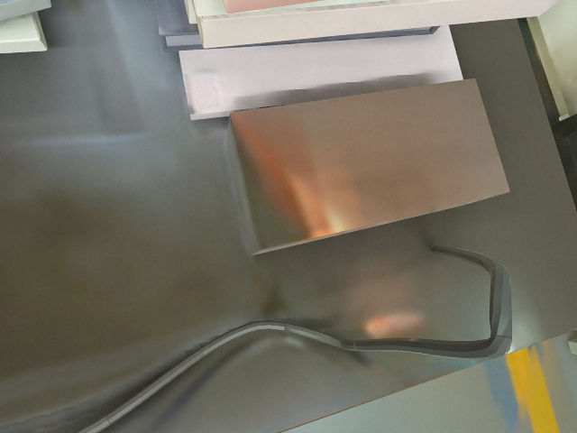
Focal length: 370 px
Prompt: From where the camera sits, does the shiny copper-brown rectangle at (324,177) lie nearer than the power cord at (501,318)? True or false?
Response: False.

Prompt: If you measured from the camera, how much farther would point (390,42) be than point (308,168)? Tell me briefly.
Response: About 71 millimetres further away.

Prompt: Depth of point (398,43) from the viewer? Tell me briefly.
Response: Estimated at 273 millimetres.

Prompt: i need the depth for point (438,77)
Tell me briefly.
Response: Depth: 276 millimetres.

